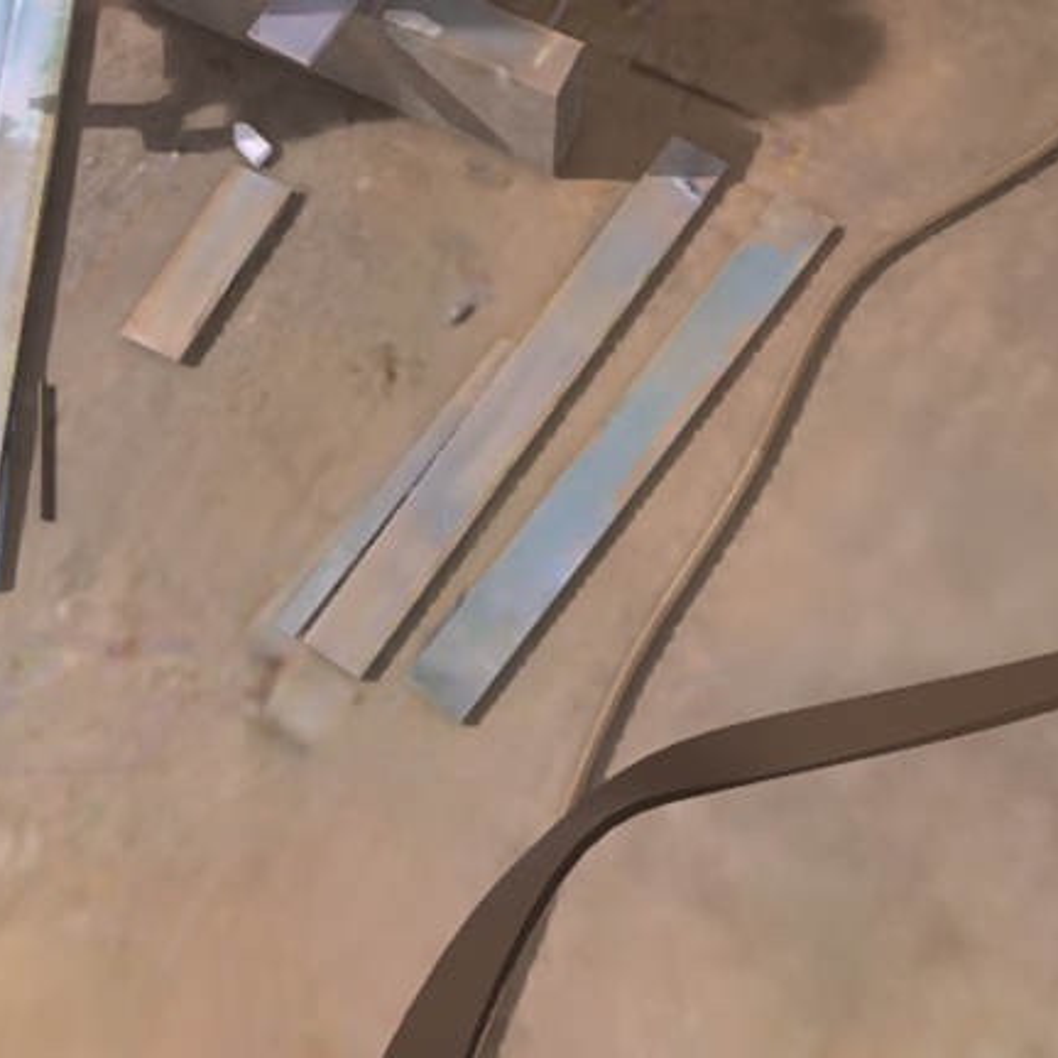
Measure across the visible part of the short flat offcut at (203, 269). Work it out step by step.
True size ≈ 16.0 cm
Opposite edges: (150, 349), (266, 176)
Size in pixels = √((266 − 150)² + (349 − 176)²) = 208 px
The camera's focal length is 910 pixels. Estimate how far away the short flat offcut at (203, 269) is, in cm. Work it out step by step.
Depth = focal length × true size / size in pixels = 910 × 16.0 / 208 = 70.0 cm
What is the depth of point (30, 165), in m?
0.698
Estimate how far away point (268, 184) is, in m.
0.693
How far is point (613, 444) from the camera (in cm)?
64.1
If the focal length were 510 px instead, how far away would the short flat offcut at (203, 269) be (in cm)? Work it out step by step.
Depth = focal length × true size / size in pixels = 510 × 16.0 / 208 = 39.2 cm
